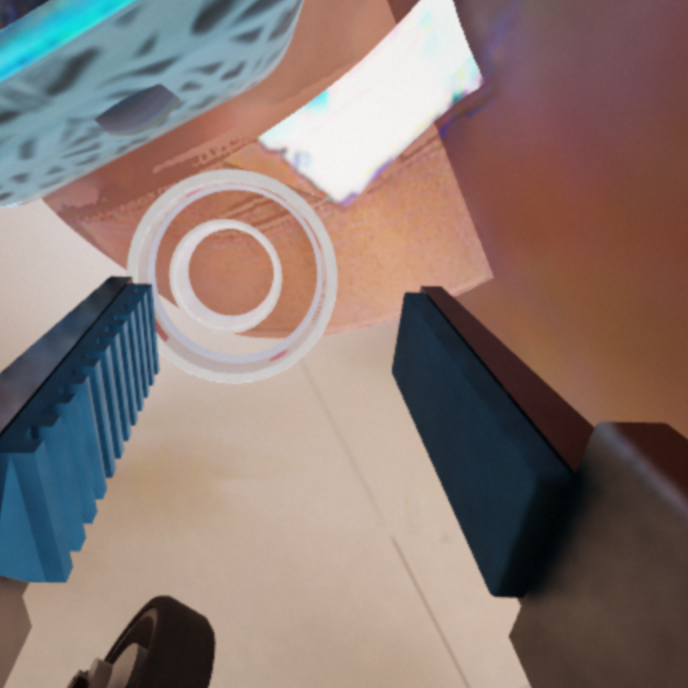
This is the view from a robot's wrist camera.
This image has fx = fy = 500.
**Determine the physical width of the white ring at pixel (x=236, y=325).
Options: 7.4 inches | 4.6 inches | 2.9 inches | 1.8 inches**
1.8 inches

